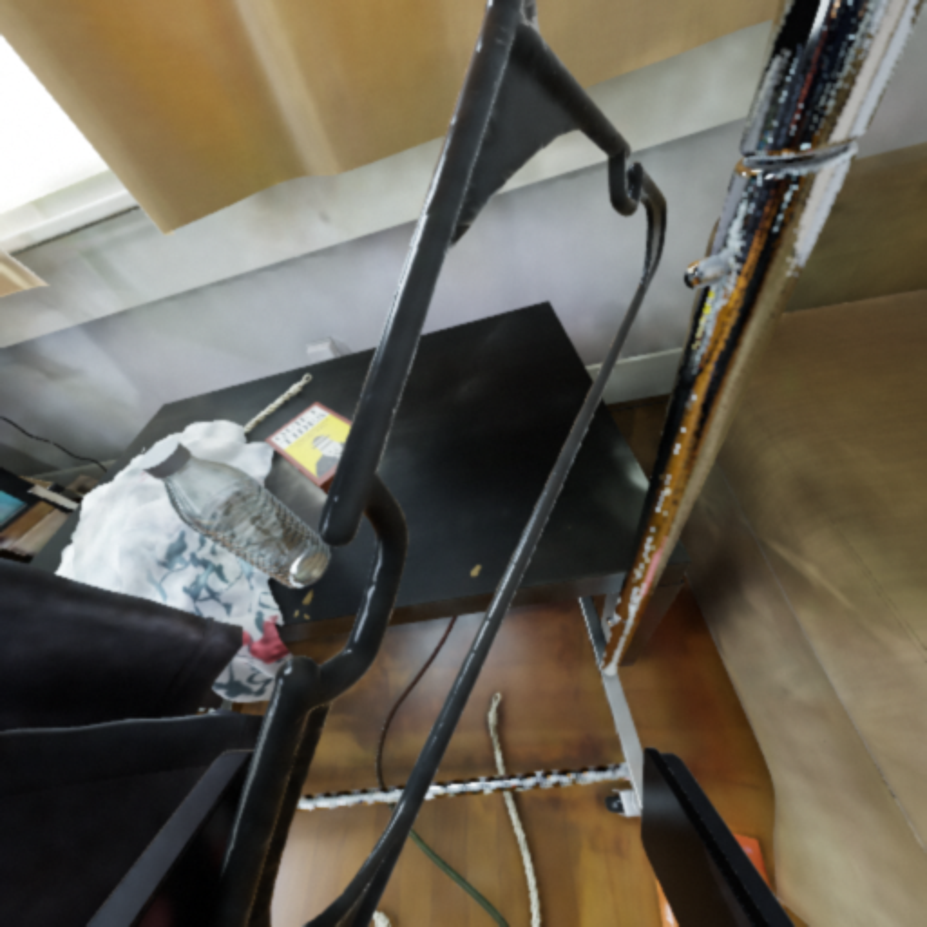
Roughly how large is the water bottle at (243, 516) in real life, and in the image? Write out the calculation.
True span ≈ 17.5 cm
Opposite edges: (177, 472), (325, 571)
Span in pixels = √((325 − 177)² + (571 − 472)²) = 178 px
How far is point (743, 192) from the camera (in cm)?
8.7
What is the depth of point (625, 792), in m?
0.491
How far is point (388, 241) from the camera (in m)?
0.759
